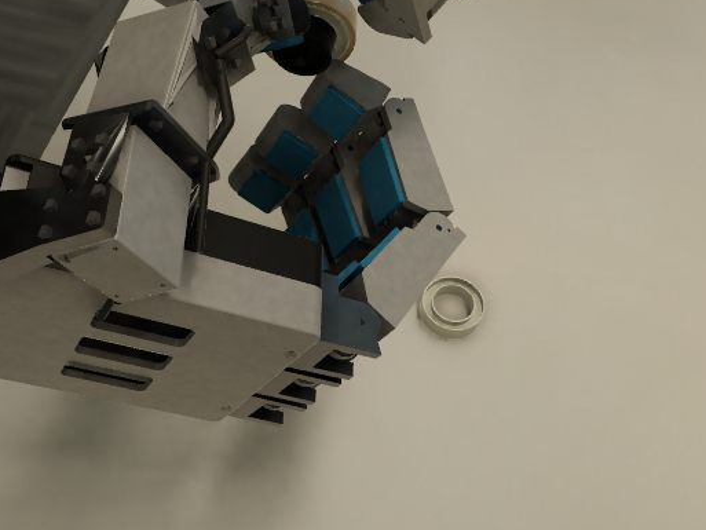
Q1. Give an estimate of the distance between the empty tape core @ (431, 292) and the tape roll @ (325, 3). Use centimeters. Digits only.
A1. 25

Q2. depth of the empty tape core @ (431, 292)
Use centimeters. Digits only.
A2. 55

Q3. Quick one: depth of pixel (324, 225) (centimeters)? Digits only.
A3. 39

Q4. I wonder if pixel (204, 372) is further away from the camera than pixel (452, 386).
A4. no

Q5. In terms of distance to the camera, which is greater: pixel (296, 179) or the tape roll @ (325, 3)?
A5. pixel (296, 179)

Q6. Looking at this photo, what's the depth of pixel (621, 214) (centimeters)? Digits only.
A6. 60

